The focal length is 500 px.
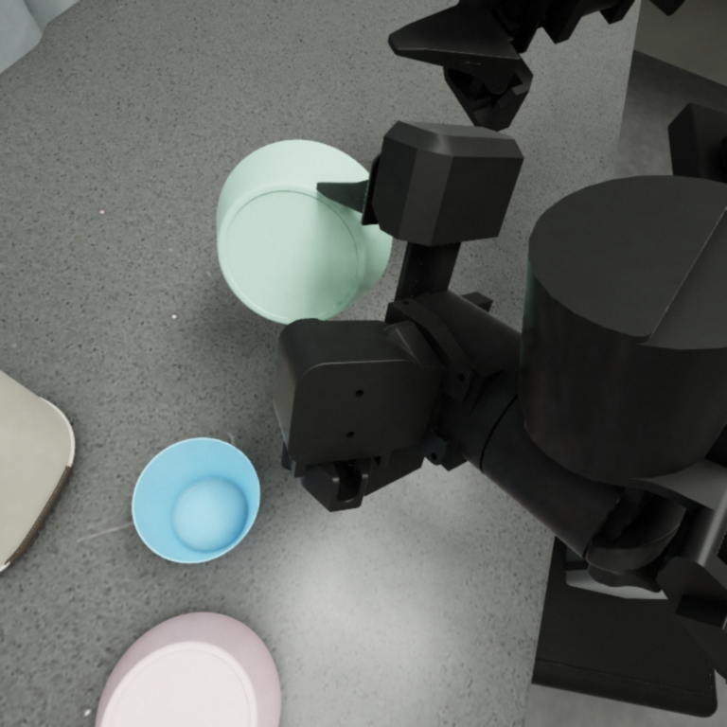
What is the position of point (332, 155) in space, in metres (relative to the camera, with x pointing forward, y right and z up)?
(0.293, -0.018, 0.121)

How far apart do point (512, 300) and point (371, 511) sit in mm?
254

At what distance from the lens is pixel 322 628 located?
0.36 metres

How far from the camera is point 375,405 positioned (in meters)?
0.19

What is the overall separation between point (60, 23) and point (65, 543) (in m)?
0.56

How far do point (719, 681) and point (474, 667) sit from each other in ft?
3.93

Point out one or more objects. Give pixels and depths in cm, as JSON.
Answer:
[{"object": "blue cup", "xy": [196, 521], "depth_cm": 37.3}]

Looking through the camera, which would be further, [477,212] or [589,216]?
[477,212]

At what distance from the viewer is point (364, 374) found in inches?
7.03

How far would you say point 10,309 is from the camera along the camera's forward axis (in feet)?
1.37

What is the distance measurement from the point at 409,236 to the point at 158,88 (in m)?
0.49

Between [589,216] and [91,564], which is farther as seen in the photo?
[91,564]

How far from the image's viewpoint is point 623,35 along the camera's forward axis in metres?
0.73

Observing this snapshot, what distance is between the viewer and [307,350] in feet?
0.58

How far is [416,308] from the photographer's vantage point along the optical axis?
206 millimetres

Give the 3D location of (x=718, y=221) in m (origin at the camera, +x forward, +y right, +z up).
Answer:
(0.114, 0.080, 0.032)

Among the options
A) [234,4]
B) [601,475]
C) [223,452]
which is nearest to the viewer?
[601,475]

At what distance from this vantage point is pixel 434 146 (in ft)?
0.58
